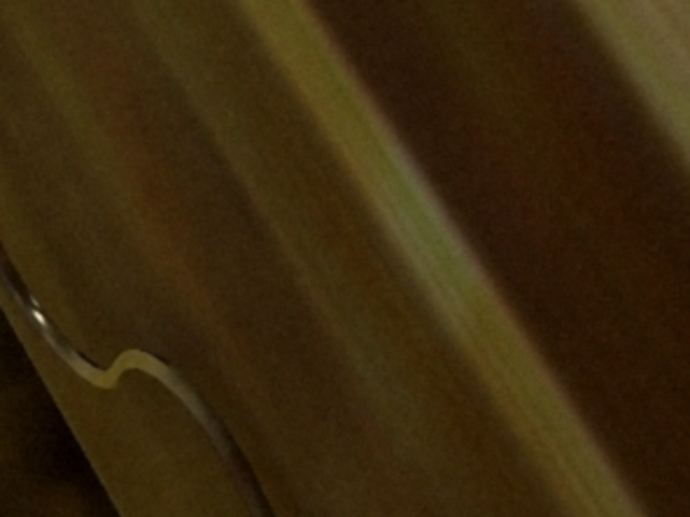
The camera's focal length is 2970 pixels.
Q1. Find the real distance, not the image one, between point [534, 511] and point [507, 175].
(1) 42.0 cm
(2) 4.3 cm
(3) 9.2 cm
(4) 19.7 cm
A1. 2

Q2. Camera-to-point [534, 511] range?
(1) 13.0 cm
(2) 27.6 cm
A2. 2

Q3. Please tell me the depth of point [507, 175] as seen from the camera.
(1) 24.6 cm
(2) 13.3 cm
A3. 1

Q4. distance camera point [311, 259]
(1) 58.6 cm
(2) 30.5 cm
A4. 2

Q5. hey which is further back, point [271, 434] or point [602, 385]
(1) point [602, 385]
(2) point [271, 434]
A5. 2

